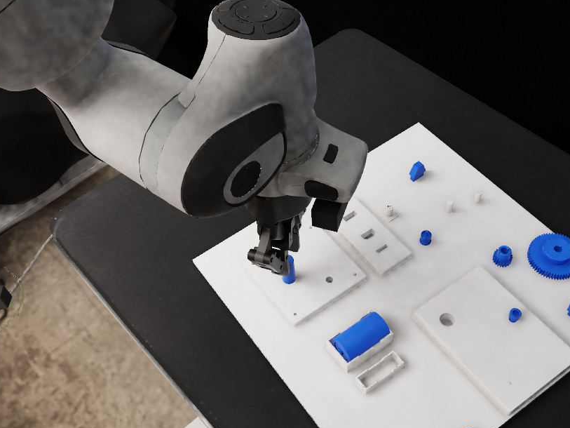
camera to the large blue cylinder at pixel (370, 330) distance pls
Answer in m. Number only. 0.763
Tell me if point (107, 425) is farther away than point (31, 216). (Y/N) N.
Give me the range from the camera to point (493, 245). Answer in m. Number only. 0.857
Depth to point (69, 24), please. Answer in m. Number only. 0.320
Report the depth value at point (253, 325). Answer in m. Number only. 0.812
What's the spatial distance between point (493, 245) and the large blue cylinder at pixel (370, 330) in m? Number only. 0.210
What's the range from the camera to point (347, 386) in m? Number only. 0.759
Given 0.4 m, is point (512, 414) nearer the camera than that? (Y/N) N.
